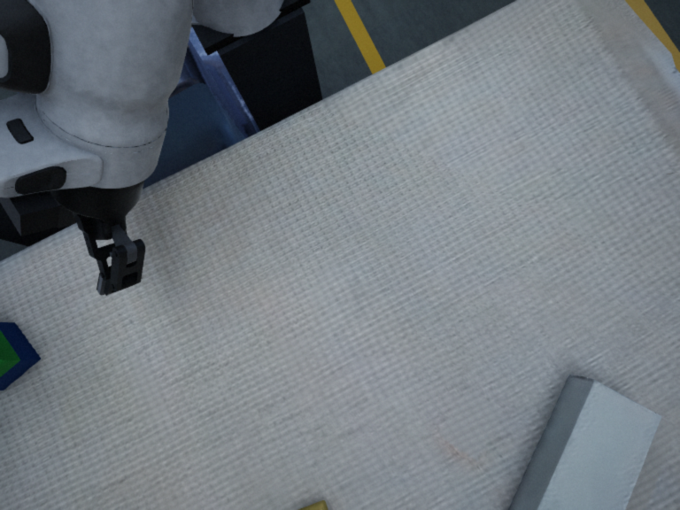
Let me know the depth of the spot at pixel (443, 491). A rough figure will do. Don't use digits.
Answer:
fifty-five centimetres
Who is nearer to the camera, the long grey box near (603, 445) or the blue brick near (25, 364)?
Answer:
the long grey box
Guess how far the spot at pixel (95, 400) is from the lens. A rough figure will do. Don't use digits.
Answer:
fifty-nine centimetres
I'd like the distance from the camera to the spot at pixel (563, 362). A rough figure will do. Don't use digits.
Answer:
fifty-six centimetres
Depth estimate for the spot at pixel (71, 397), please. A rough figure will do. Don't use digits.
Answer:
sixty centimetres
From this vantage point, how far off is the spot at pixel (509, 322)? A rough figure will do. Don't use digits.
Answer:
fifty-seven centimetres
